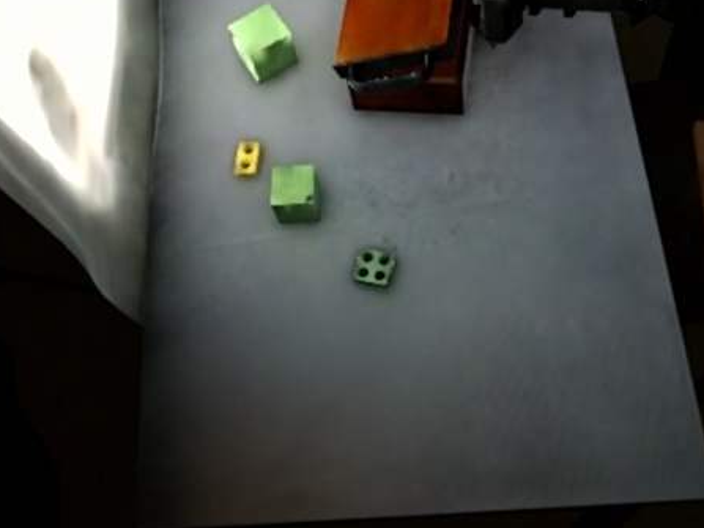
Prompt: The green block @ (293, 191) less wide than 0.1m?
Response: yep

